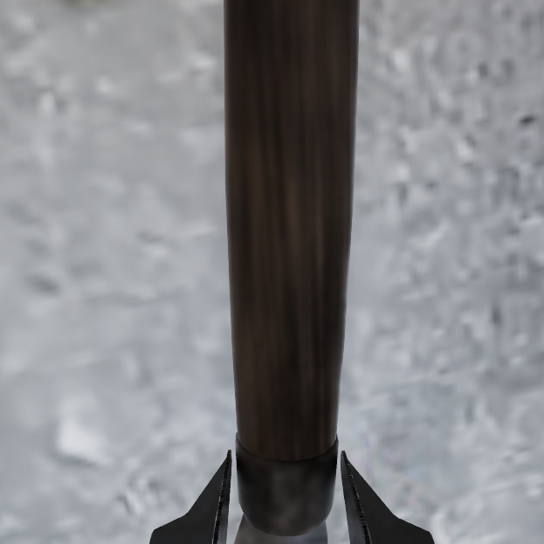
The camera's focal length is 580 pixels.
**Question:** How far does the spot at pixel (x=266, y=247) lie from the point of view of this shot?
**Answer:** Around 0.112 metres.

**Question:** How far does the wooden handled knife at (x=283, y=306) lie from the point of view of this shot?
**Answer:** Around 0.115 metres.

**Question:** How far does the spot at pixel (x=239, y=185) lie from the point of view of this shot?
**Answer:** Around 0.113 metres.

